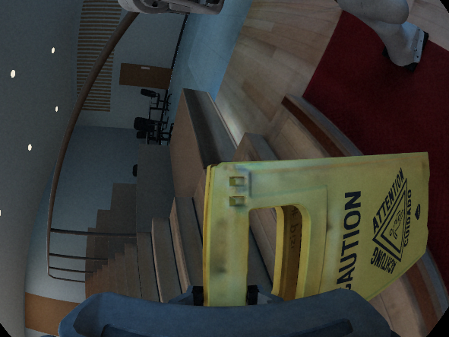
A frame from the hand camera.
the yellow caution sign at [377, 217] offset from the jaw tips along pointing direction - 3.6 cm.
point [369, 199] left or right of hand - Right.
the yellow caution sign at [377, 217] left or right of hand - Right.
